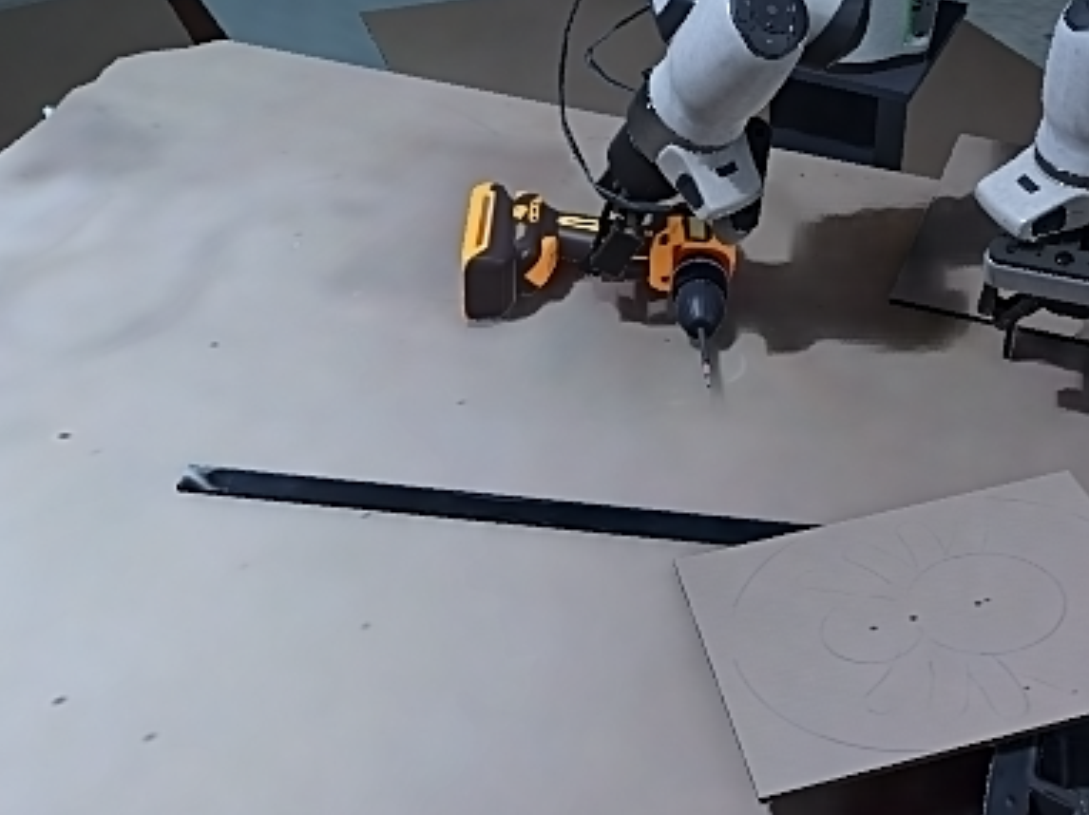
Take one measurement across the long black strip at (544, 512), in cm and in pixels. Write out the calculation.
Real span ≈ 46.9 cm
Edge pixels: (182, 478), (777, 535)
Span in the image = √((777 - 182)² + (535 - 478)²) = 598 px
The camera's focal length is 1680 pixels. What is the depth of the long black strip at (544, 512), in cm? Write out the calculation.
Depth = focal length · real span / span in the image = 1680 · 46.9 / 598 = 131.8 cm
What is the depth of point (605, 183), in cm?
155.5
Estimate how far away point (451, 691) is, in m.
1.160
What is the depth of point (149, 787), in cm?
109.1
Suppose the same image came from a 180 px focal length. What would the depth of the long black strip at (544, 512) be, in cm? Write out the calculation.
Depth = focal length · real span / span in the image = 180 · 46.9 / 598 = 14.1 cm
